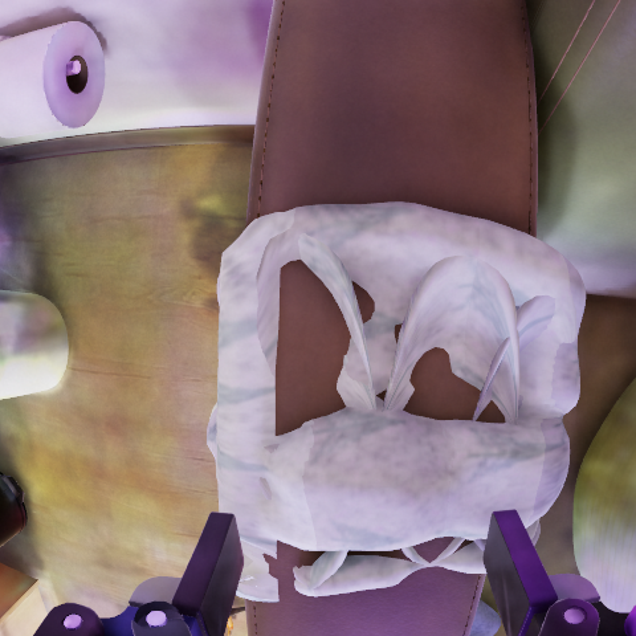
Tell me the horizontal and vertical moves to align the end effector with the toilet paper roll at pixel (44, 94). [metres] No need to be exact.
left: 0.29, then up: 0.22
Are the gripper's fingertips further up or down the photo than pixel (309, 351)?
Down
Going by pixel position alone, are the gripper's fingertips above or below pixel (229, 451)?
Below
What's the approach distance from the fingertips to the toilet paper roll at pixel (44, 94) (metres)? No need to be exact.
0.23
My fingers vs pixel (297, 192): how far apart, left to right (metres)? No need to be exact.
left: 0.02
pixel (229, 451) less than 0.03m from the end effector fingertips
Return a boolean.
False
